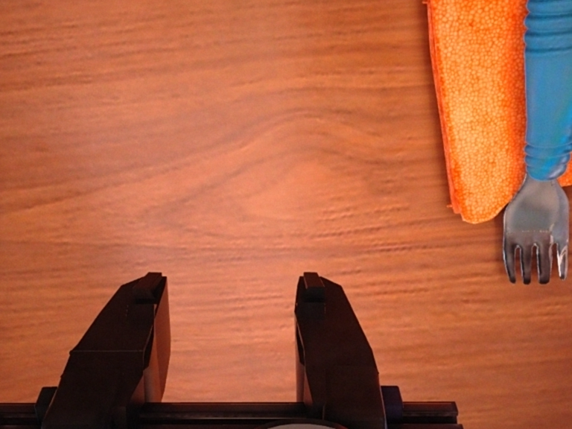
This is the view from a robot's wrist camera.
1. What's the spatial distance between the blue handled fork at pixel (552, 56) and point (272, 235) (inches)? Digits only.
5
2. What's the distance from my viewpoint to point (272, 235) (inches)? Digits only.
11
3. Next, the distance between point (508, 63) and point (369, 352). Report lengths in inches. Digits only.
5
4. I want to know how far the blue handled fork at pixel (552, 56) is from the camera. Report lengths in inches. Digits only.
9
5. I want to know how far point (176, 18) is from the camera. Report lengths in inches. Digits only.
9
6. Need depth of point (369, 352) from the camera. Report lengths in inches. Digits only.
6
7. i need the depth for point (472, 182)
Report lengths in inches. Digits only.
10
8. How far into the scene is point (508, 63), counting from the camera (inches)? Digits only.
9
